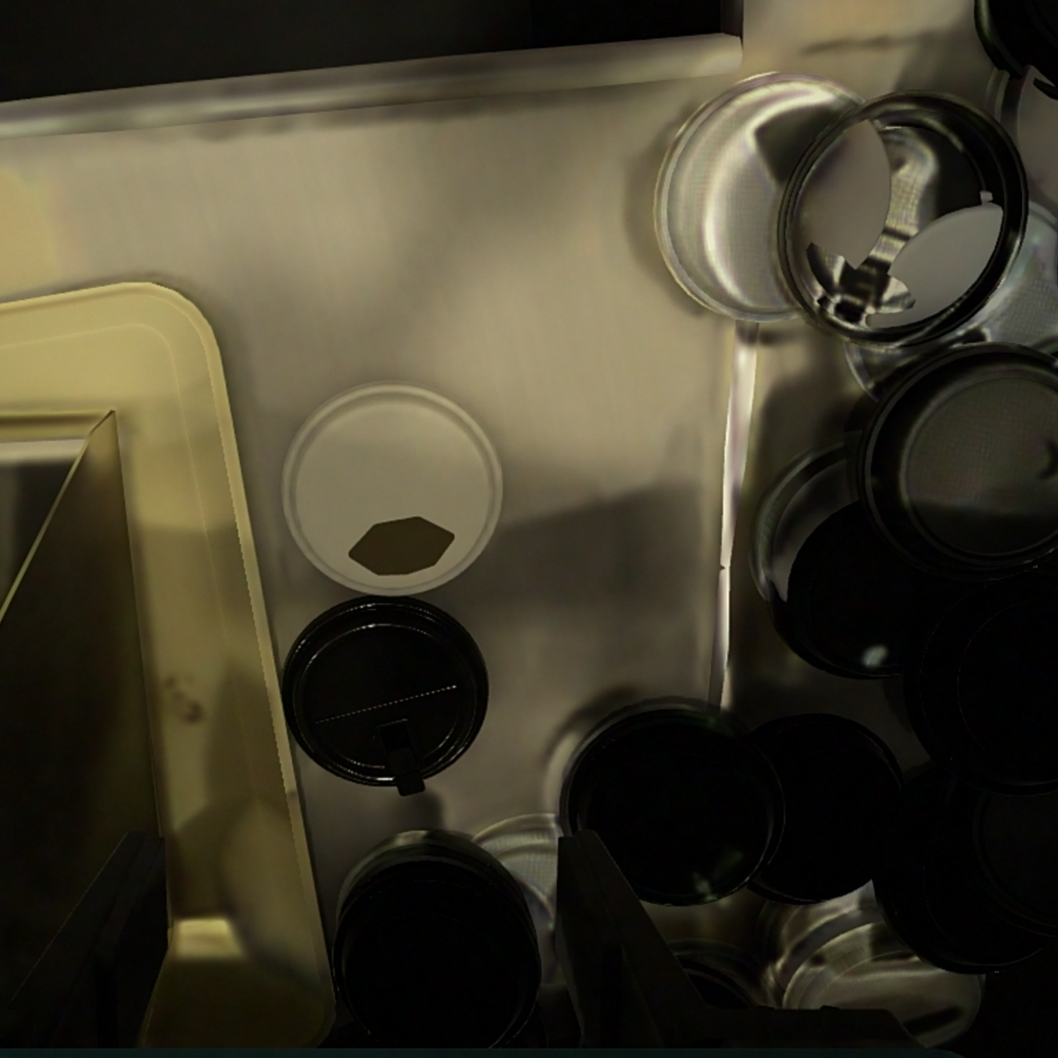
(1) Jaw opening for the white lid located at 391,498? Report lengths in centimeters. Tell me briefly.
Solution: 9.0 centimeters wide.
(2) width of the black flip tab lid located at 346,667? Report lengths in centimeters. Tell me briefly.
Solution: 9.0 centimeters
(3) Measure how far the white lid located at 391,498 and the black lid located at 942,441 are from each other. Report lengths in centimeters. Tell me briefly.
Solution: ~20.5 centimeters
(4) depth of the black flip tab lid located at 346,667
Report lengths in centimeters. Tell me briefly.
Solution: It's roughly 47.5 centimeters from the lens.
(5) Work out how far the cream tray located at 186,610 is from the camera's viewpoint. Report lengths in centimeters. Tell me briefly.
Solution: 46.3 centimeters or so.
